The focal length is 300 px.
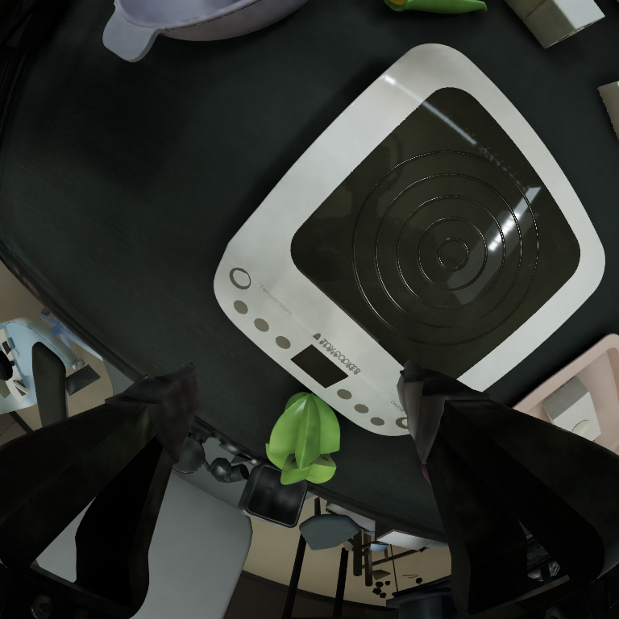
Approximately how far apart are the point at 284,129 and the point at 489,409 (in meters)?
0.157

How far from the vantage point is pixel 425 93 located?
0.098m

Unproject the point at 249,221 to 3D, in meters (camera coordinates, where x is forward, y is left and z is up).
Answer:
(0.132, 0.027, 0.040)

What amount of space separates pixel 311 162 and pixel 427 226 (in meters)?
0.057

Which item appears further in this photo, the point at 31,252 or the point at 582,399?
the point at 31,252

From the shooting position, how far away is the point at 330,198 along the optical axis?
0.123 m

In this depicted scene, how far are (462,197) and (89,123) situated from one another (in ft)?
0.811

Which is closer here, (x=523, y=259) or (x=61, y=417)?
(x=523, y=259)

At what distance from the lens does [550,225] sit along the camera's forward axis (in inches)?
4.25

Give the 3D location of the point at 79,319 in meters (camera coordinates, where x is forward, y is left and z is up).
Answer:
(0.222, 0.211, -0.009)

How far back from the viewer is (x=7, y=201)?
18.9cm

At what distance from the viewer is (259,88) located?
0.442 feet

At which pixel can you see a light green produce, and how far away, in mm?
[305,417], 175 mm

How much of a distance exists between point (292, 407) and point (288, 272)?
0.088m

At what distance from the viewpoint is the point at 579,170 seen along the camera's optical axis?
0.386 ft

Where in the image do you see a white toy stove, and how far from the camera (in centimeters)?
(429, 172), 11.1 centimeters

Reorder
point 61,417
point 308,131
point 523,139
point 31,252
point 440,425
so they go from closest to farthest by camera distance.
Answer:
point 440,425, point 523,139, point 308,131, point 31,252, point 61,417

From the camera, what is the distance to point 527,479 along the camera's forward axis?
34 mm

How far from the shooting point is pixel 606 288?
0.140 m
